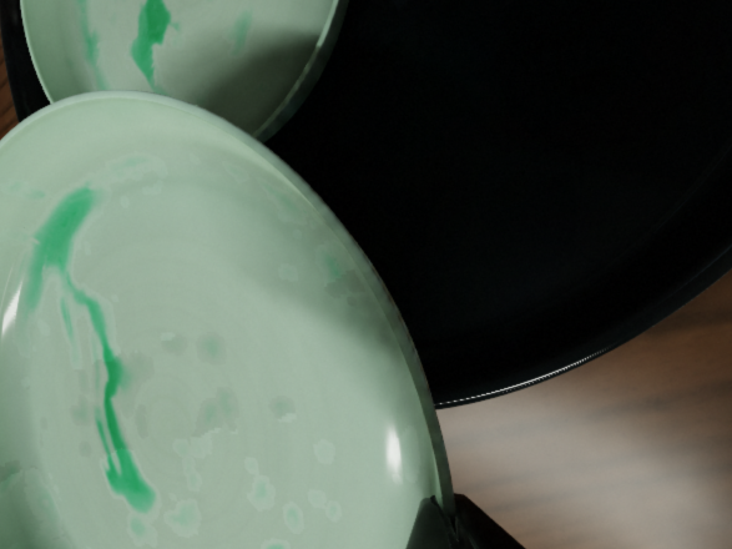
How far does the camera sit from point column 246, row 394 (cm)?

approximately 10.2 cm

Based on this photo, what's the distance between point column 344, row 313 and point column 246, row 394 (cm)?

approximately 3.9 cm

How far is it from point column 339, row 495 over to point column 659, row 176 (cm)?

approximately 14.0 cm

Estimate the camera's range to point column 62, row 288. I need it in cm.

approximately 13.4 cm

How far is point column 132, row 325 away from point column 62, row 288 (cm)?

approximately 3.7 cm

